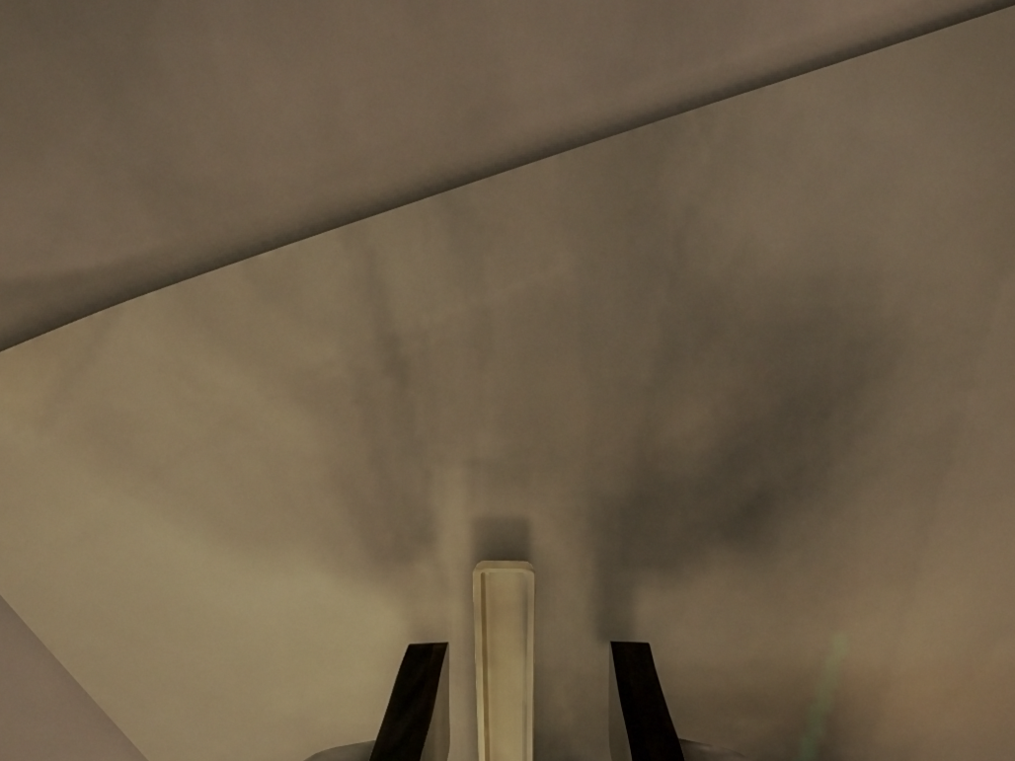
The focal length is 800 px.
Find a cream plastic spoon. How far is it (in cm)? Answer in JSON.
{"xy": [495, 606], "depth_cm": 14.5}
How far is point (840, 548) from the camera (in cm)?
15.1
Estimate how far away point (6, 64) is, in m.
0.110
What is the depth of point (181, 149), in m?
0.116
